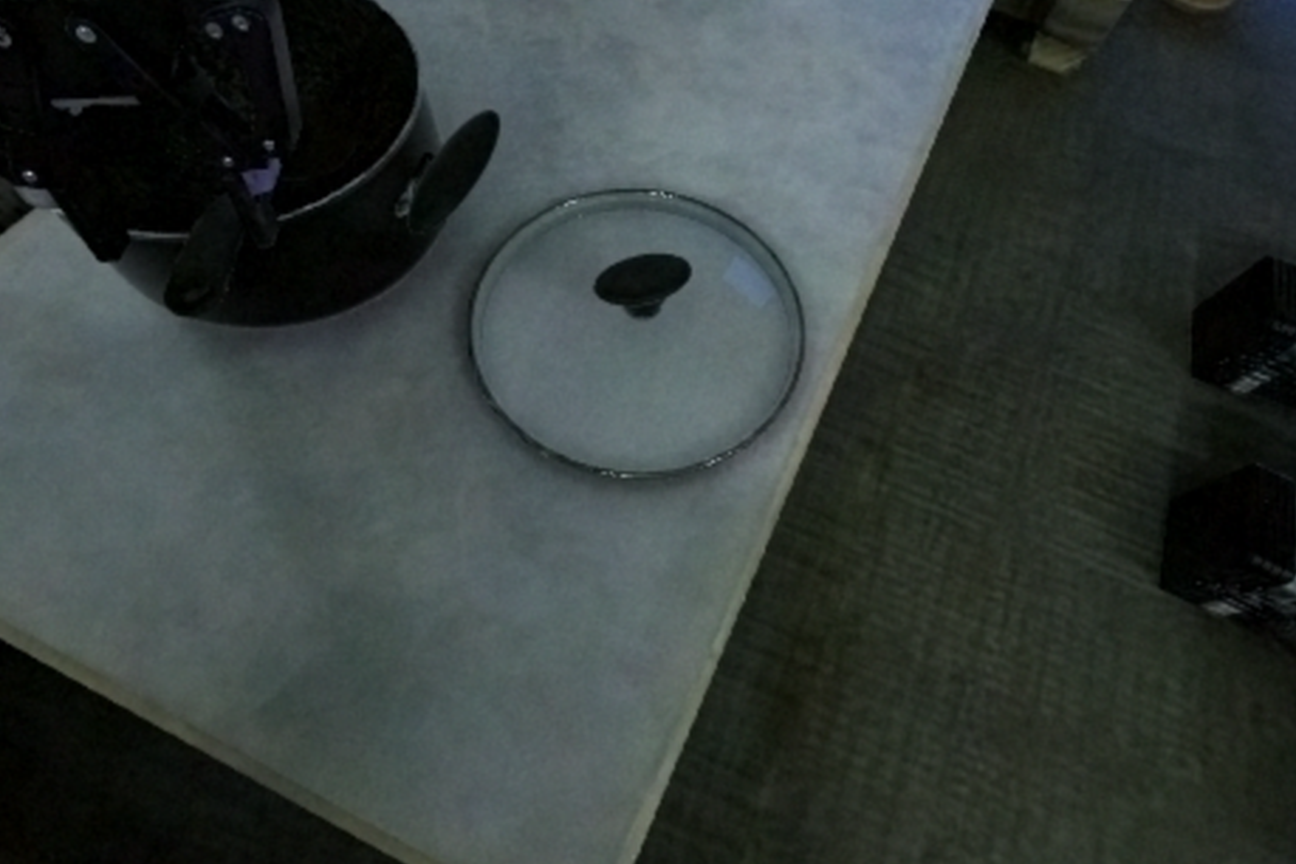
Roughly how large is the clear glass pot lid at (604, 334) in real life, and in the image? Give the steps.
True span ≈ 23.1 cm
Opposite edges: (466, 334), (804, 334)
Span in the image = 804 − 466 = 338 px
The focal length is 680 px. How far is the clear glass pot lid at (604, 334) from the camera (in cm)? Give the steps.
Distance = focal length × true span / span in the image = 680 × 23.1 / 338 = 46.5 cm
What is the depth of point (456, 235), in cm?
50.6
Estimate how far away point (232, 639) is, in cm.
37.3
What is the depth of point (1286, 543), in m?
0.79
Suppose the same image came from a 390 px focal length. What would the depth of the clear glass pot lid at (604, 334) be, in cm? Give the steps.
Distance = focal length × true span / span in the image = 390 × 23.1 / 338 = 26.7 cm
